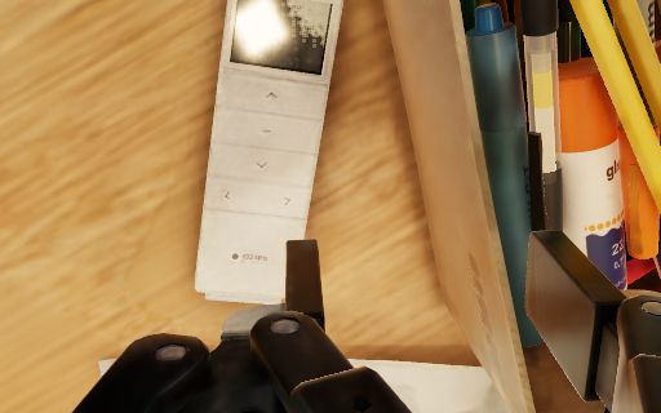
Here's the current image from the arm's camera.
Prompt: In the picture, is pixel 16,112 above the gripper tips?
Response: Yes.

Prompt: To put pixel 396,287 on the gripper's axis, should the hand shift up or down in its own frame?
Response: In the tool frame, pointing straight at pixel 396,287 requires the gripper to move down.

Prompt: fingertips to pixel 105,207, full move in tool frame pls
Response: You'd move 4.2 inches left, 1.2 inches down and 5.0 inches forward.

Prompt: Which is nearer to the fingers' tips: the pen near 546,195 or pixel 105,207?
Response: Looks like the pen near 546,195.

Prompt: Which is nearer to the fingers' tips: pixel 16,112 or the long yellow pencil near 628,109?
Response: Looks like the long yellow pencil near 628,109.

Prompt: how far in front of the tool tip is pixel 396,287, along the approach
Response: Pixel 396,287: 5.5 inches.

